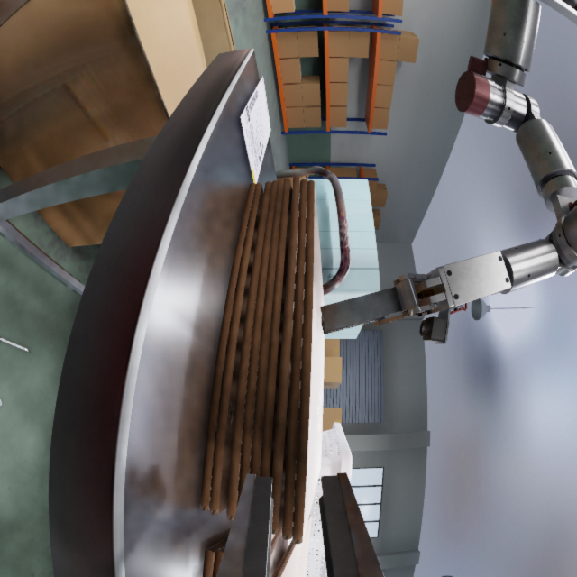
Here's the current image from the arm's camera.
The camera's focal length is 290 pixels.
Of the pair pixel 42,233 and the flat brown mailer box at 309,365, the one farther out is pixel 42,233.
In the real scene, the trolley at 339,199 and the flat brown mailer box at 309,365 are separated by 84.5 centimeters, point to point.
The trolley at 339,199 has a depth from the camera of 92.3 centimeters.
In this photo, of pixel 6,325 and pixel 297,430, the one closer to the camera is pixel 297,430.
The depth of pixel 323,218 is 99.1 centimeters.
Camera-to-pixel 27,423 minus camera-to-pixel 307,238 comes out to 33.9 centimeters.
